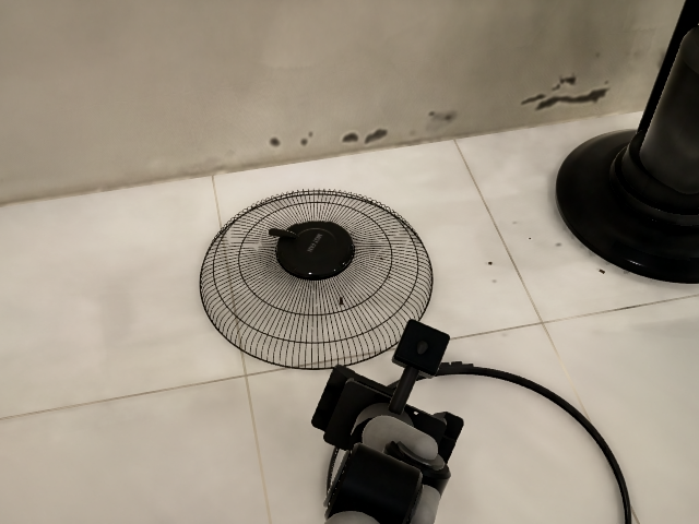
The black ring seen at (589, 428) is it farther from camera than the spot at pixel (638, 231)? No
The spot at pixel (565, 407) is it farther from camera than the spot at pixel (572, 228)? No
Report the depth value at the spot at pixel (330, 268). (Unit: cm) 108.1 cm
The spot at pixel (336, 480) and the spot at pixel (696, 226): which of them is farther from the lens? The spot at pixel (696, 226)
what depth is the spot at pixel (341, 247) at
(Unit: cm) 110.5 cm
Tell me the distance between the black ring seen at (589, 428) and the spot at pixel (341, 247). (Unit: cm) 38.0 cm
